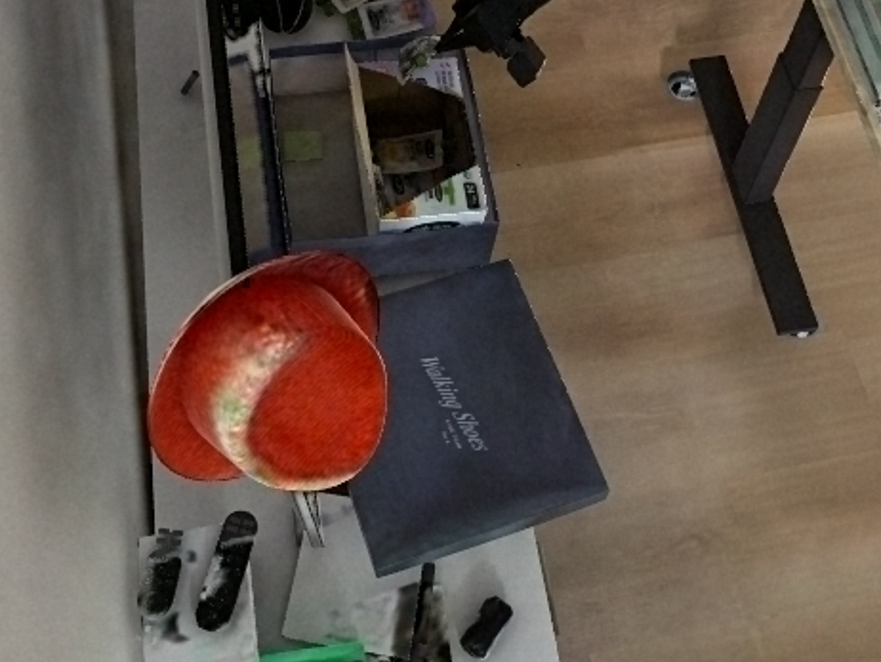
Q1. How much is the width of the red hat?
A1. Around 179 millimeters.

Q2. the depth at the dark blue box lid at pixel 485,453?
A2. Around 1378 millimeters.

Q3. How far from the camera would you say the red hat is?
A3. Around 922 millimeters.

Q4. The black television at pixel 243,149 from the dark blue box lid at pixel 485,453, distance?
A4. Around 489 millimeters.

